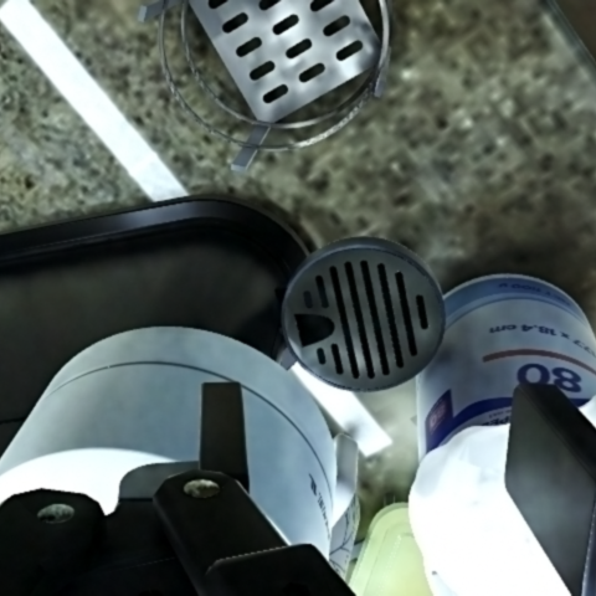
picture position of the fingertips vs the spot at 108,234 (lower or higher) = lower
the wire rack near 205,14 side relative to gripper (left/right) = left
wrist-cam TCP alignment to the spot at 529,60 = right 15.0 centimeters / up 4.5 centimeters
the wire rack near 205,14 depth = 52.2 centimeters
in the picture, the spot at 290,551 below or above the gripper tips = below
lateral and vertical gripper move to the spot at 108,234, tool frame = left 9.0 centimeters / down 6.5 centimeters
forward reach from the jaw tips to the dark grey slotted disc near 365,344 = 34.1 centimeters
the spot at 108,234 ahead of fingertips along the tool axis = 41.9 centimeters
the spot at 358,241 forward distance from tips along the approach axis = 32.6 centimeters
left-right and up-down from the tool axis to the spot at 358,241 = right 5.3 centimeters / down 4.7 centimeters
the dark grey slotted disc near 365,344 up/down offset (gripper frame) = down 11.1 centimeters
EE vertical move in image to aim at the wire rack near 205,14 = up
